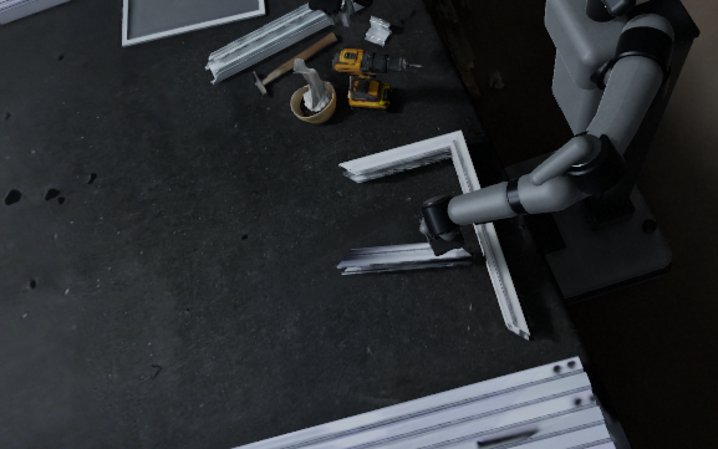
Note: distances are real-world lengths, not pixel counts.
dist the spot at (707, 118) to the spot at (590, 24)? 1.52 metres
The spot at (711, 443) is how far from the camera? 2.42 metres
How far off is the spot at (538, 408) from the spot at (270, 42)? 1.14 metres
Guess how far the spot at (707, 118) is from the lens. 2.76 metres
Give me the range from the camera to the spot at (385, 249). 1.75 metres
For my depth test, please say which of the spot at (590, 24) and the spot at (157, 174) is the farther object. the spot at (157, 174)
